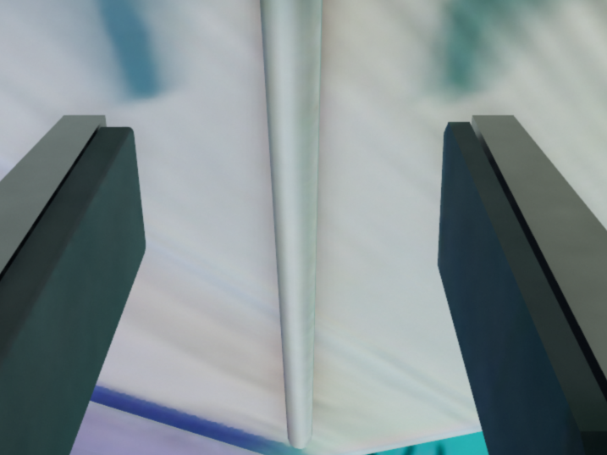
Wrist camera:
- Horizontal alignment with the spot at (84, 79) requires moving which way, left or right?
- Left, no doubt.
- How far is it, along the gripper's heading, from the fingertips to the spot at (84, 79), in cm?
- Close to 1.9 centimetres.
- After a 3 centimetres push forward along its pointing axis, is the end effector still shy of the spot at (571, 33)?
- no
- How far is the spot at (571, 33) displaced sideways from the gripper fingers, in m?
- It's 0.032 metres right.
